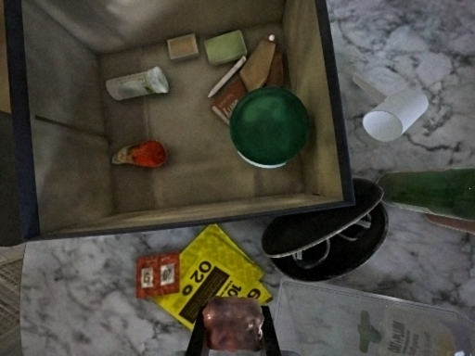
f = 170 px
- the small green plastic tub near (272, 124) measured width: 8.9 cm
- the small red packet near (152, 282)/the small green plastic tub near (272, 124) farther from lens: The small red packet
